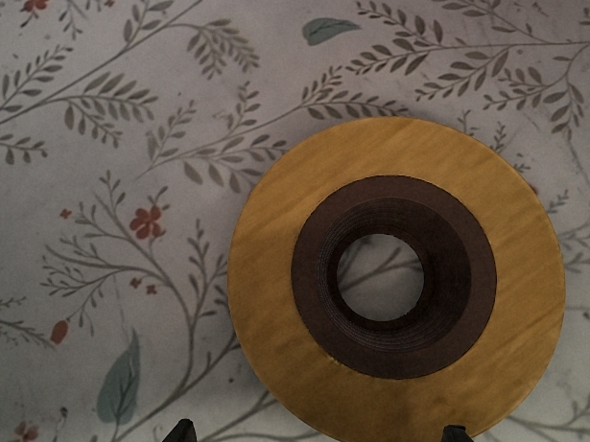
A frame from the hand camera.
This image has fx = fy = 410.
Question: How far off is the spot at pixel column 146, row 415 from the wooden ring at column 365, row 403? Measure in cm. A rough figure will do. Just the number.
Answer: 8

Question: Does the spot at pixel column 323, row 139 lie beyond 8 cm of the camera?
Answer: yes

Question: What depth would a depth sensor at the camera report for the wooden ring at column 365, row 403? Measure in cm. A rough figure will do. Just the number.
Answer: 12

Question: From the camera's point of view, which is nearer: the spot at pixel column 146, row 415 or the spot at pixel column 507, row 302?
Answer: spot at pixel column 507, row 302

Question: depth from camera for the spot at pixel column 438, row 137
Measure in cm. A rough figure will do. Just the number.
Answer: 13

